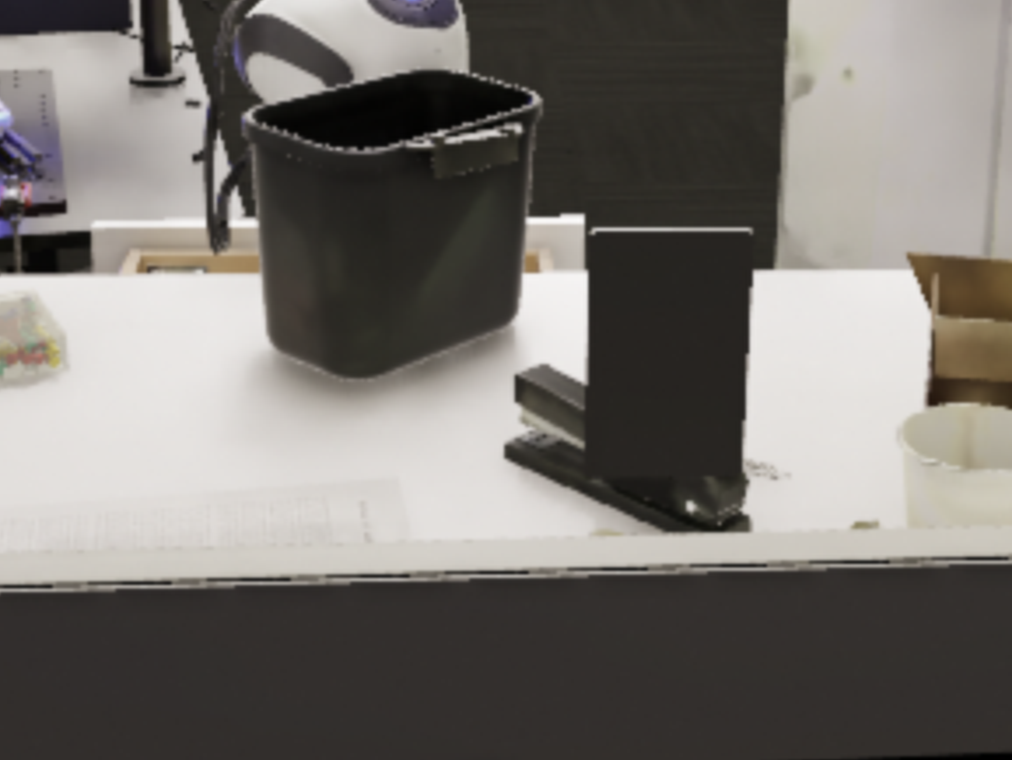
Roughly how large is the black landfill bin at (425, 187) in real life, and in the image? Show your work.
True span: about 18.3 cm
Opposite edges: (259, 239), (528, 209)
Span in pixels = sqrt((528 - 259)^2 + (239 - 209)^2) = 271 px
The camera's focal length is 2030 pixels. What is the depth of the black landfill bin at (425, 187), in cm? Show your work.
Depth = focal length * true span / span in pixels = 2030 * 18.3 / 271 = 137.1 cm
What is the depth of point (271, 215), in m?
1.33
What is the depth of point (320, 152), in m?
1.27
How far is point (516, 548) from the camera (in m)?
0.93
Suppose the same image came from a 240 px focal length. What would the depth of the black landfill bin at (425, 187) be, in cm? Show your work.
Depth = focal length * true span / span in pixels = 240 * 18.3 / 271 = 16.2 cm
